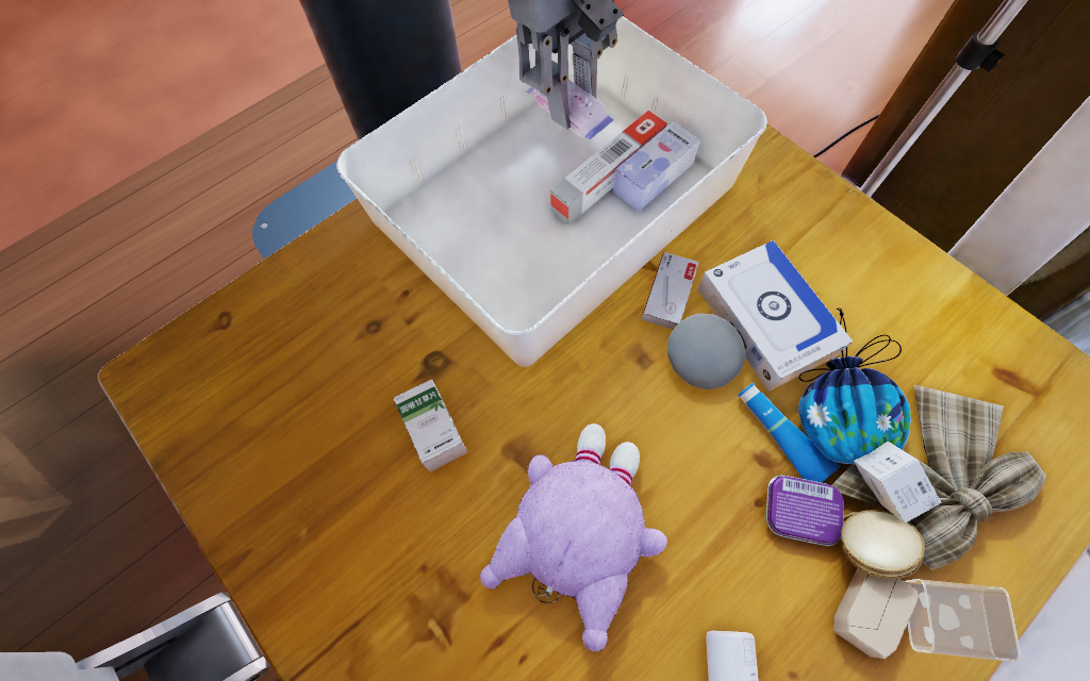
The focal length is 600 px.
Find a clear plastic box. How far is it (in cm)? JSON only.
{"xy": [937, 609], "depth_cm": 42.0}
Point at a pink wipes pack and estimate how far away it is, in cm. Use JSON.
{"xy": [583, 121], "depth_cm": 58.0}
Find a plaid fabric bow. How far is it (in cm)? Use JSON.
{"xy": [953, 442], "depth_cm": 49.1}
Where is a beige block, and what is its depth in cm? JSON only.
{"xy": [857, 615], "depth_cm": 42.5}
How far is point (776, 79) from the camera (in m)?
1.524
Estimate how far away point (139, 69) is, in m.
1.579
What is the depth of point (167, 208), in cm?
139.4
